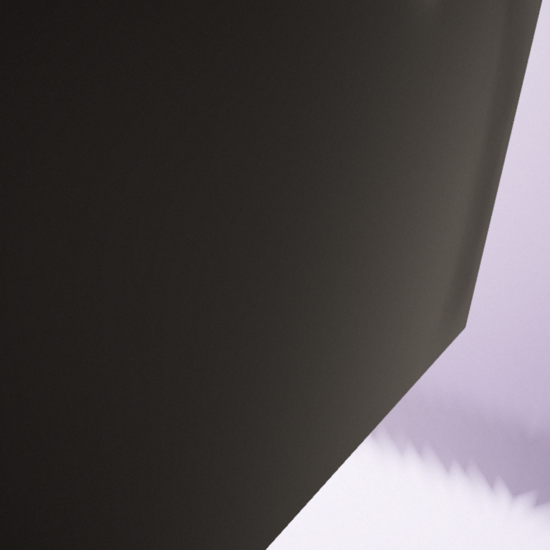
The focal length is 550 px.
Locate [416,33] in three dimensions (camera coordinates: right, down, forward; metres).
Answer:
(0.373, -0.637, 1.453)

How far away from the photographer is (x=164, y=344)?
0.818 m

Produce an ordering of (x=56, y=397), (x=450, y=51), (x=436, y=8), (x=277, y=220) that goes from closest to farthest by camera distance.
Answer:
(x=56, y=397)
(x=277, y=220)
(x=436, y=8)
(x=450, y=51)

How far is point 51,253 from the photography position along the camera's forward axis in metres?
0.602

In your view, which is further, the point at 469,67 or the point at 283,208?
the point at 469,67

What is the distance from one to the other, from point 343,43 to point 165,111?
0.541m

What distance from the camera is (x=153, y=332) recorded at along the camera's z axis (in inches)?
31.07

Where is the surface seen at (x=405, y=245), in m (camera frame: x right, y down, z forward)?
(0.441, -0.100, 1.859)

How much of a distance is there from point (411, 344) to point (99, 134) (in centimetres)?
190.7

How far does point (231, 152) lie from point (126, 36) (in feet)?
0.867

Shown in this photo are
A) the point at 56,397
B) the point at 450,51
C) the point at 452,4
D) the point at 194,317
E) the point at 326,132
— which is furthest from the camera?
the point at 450,51

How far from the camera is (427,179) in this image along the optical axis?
6.257 feet

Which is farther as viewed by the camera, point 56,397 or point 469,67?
point 469,67

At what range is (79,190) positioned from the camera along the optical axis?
2.013ft

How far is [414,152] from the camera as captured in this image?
169.0 centimetres

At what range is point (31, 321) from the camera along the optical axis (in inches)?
23.61

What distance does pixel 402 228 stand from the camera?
1774 mm

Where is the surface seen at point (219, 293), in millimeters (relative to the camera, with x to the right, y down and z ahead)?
(-92, 32, 917)

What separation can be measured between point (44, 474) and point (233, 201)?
1.551 feet

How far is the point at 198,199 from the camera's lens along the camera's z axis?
0.805 meters

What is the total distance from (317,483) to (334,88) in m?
1.125

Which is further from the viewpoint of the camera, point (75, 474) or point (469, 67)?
point (469, 67)

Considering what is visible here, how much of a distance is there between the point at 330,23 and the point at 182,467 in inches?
33.25
